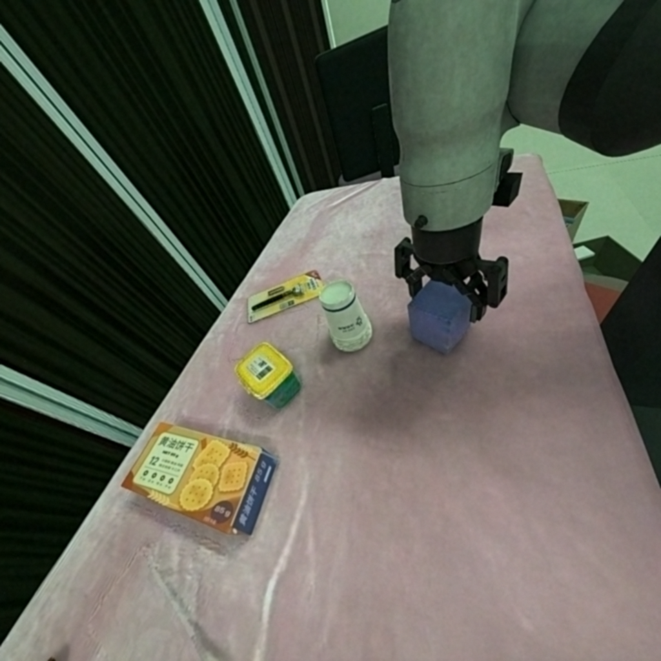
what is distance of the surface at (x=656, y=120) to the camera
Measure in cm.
15.1 centimetres
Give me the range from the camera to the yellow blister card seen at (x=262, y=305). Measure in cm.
61.5 centimetres
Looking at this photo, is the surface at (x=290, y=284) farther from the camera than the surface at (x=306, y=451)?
yes
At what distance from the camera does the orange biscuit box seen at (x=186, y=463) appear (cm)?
37.3 centimetres
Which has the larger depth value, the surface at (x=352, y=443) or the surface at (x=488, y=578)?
the surface at (x=352, y=443)
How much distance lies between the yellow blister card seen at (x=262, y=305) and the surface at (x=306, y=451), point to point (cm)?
34.5 centimetres
